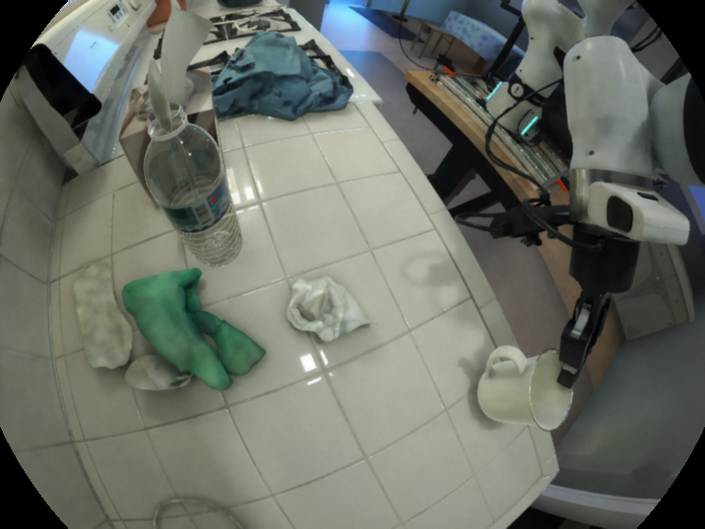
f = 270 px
1. Which sits in front relative to the camera, pixel (184, 429) or pixel (373, 113)? Tell me briefly.
Weighing pixel (184, 429) against pixel (373, 113) for camera distance, the nearer is pixel (184, 429).
2. the depth at the plastic water bottle at (168, 173) in cm? Tell me briefly.
The distance between the lens and the plastic water bottle at (168, 173) is 13.8 centimeters.
3. Depth of the green cloth at (172, 327) from the viewer in cm? Tell me briefly.
The camera is separated from the green cloth at (172, 327) by 21.1 centimeters.
4. Along the viewing direction, how far away is the blue cloth at (256, 85) in cm? Tell me briefly.
In camera coordinates, the blue cloth at (256, 85) has a depth of 35.8 centimeters.
5. Looking at this photo, what's the depth of the white mug at (516, 401) in cm? Tell me briefly.
The white mug at (516, 401) sits 20.9 centimeters from the camera.
